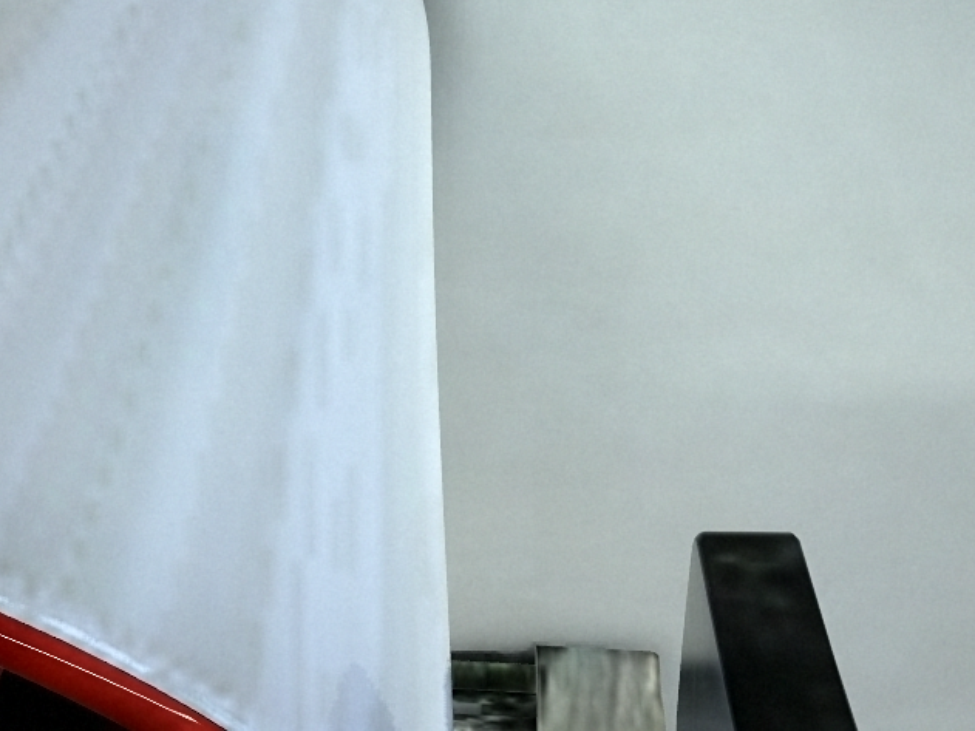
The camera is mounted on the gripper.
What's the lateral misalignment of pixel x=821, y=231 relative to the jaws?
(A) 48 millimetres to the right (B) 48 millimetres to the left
(A) 48 millimetres to the right

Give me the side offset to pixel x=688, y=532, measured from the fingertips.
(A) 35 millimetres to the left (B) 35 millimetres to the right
(B) 35 millimetres to the right

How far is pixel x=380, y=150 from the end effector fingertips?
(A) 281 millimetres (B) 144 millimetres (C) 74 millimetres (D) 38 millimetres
(D) 38 millimetres

